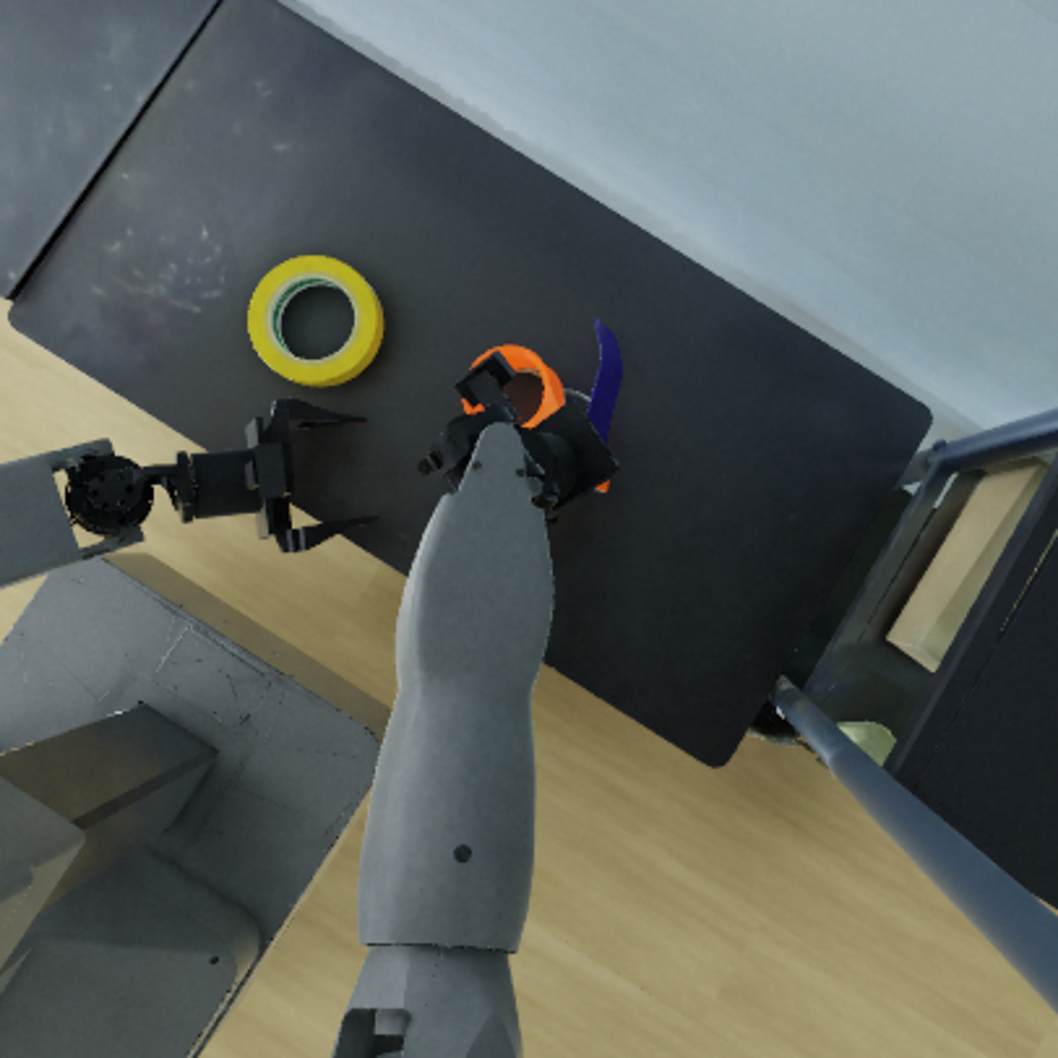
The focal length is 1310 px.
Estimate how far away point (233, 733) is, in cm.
167.6
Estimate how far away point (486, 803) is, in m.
0.78
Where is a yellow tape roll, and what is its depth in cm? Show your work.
Position in the image: (358, 290)
Opposite edges: (247, 320), (382, 320)
Size in pixels = 382 - 247 = 135 px
Real size: about 12.3 cm
Depth = focal length * real size / size in pixels = 1310 * 12.3 / 135 = 119.4 cm
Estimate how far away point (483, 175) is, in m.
1.25
